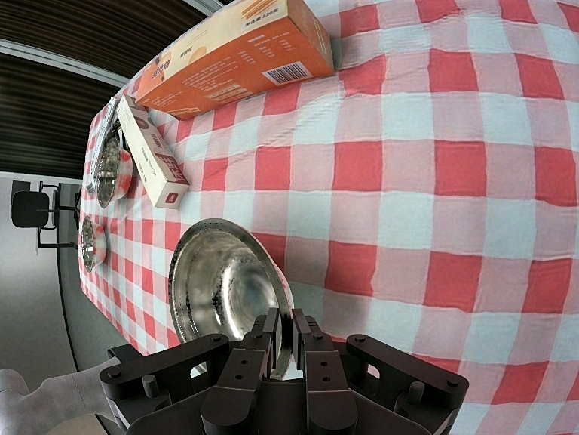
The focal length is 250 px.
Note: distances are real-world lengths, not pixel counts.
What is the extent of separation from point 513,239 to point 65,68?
105.4 cm

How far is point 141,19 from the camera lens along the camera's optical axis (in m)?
0.386

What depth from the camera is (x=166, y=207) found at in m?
0.292

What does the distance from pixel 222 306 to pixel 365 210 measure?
151 millimetres

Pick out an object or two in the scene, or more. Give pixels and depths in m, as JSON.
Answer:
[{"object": "orange food box", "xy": [196, 74], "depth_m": 0.204}, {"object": "long white box", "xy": [160, 190], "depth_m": 0.269}]

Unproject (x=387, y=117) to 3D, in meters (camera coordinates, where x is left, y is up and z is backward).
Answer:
(-0.077, 0.079, -0.179)

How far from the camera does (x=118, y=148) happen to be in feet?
1.161

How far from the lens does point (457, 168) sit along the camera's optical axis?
0.150 meters

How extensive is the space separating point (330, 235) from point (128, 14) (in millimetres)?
638

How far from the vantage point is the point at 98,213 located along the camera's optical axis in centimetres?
51.8

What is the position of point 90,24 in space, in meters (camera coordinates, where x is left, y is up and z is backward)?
(0.486, 0.470, -0.348)

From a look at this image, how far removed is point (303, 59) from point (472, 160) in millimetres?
155

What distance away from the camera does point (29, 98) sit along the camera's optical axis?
1.472ft

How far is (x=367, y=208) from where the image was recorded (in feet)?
0.610

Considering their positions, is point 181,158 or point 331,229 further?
point 181,158

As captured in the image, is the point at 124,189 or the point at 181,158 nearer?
the point at 181,158

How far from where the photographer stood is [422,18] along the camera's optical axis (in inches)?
6.13

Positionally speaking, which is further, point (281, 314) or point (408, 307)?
point (408, 307)
